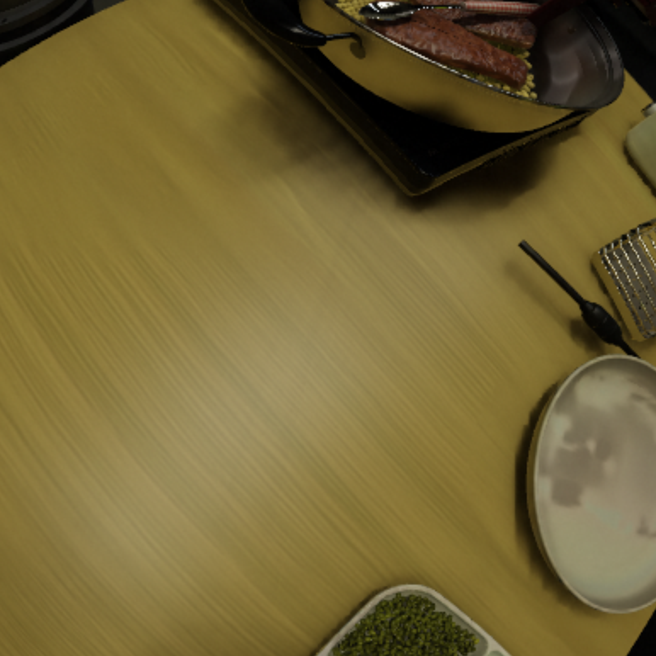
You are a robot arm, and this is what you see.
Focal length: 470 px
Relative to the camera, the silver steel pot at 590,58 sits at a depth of 12.8 inches.
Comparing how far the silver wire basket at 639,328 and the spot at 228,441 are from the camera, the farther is the silver wire basket at 639,328.
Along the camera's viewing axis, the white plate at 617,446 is 12.9 inches out.
